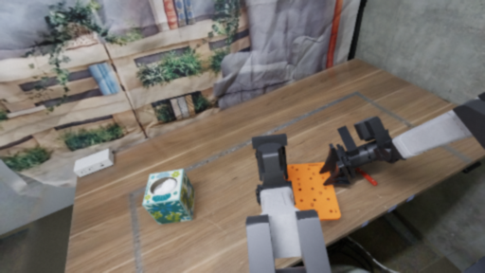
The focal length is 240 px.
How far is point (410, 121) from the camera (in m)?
0.91
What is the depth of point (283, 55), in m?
1.11
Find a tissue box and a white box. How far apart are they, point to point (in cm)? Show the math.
Tissue box: at (161, 196), depth ≈ 69.2 cm
White box: at (98, 158), depth ≈ 98.5 cm
Difference across the image ≈ 36.8 cm
Depth difference = 98.5 - 69.2 = 29.3 cm
Straight-line distance = sqrt(difference across the image^2 + depth difference^2) = sqrt(36.8^2 + 29.3^2) = 47.0 cm
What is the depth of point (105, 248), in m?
0.74
